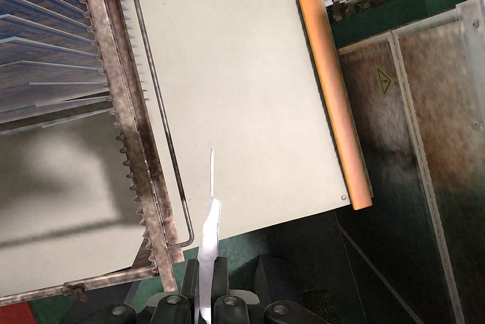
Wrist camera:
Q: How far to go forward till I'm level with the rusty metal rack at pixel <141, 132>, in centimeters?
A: Roughly 30.6 cm.
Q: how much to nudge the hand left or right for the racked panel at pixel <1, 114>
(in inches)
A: Left by 5.3 in.
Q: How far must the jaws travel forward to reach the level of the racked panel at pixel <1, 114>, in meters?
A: Roughly 0.073 m.
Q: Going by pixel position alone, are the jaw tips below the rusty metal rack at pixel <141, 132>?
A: Yes.
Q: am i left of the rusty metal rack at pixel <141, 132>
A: No.
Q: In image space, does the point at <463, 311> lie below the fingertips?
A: Yes.
